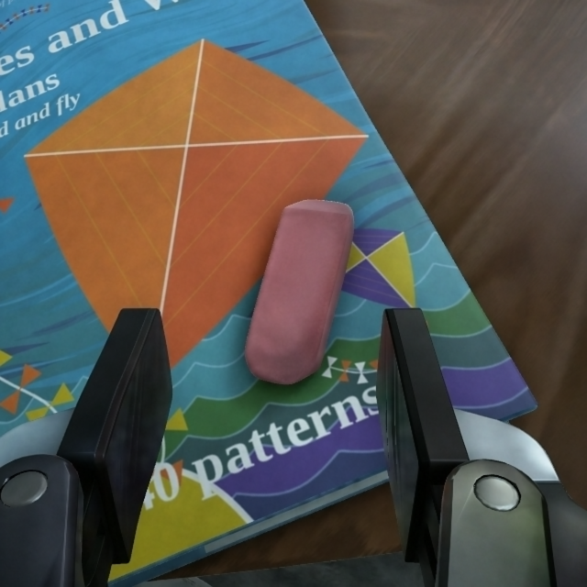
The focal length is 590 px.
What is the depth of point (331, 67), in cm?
20.1
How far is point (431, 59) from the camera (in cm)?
23.8
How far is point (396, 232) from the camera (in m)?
0.171
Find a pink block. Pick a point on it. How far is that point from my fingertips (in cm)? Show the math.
Where the fingertips would meet: pixel (273, 346), depth ≈ 11.4 cm
Pink block: pixel (285, 330), depth ≈ 15.6 cm
Ahead = object depth - fingertip depth = 15.6 - 11.4 = 4.2 cm
Right of the fingertips ≈ 0.2 cm
Down from the fingertips ≈ 0.0 cm
Total distance = √(ahead² + right² + down²) = √(4.2² + 0.2² + 0.0²) = 4.2 cm
